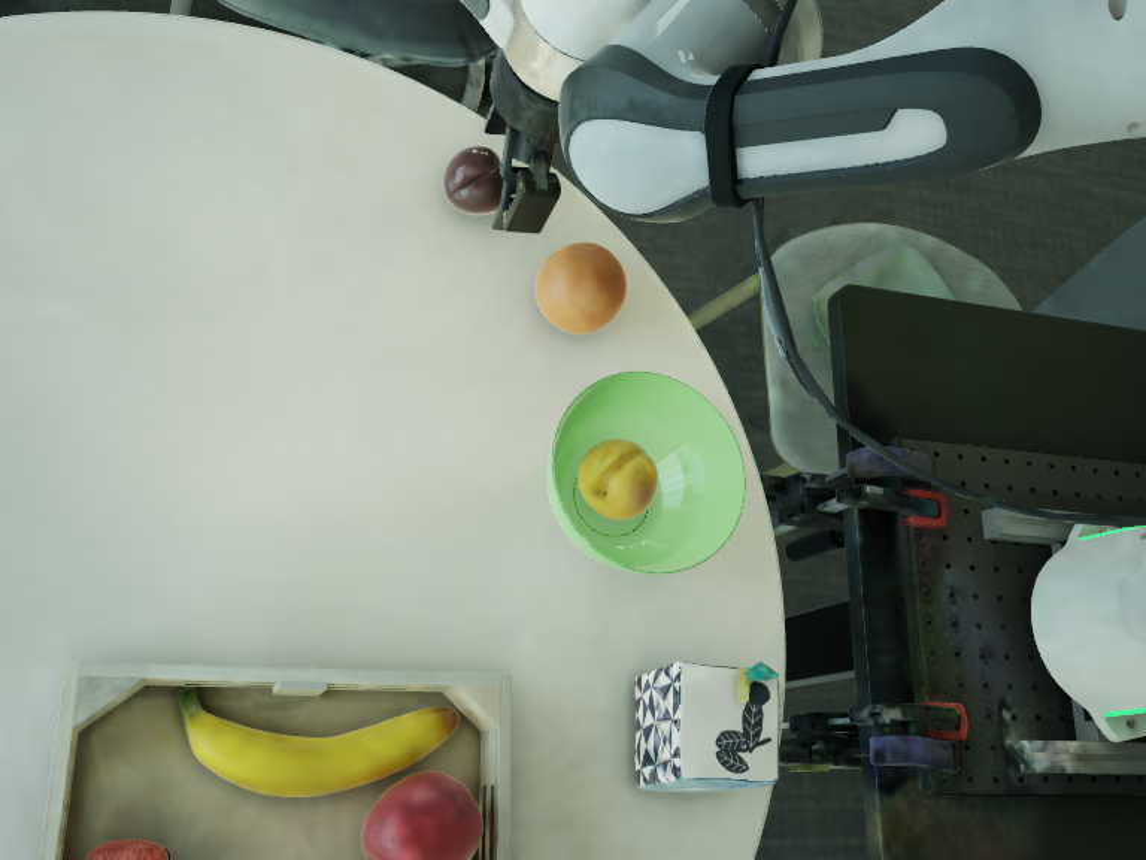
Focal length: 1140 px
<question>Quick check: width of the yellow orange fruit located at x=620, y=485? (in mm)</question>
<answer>My estimate is 62 mm.</answer>
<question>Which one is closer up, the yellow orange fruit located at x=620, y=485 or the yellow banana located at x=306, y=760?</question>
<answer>Pretty sure it's the yellow banana.</answer>
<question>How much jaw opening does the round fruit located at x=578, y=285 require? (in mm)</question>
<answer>73 mm</answer>
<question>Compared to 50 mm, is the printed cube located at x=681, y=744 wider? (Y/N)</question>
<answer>Y</answer>
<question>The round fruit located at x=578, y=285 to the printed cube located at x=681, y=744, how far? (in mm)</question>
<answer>347 mm or so.</answer>
